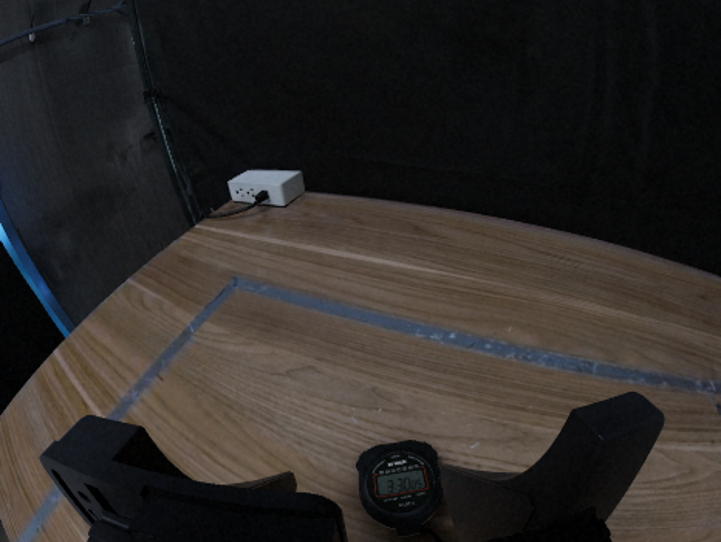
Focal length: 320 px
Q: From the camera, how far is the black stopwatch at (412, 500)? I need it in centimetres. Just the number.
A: 17.1
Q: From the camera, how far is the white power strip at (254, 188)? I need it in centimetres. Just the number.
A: 56.2
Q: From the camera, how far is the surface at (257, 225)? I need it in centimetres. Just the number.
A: 52.2
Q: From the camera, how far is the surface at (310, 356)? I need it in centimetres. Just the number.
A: 29.9
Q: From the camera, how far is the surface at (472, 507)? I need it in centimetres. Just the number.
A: 8.9
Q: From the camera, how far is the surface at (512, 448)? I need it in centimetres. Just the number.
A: 20.5
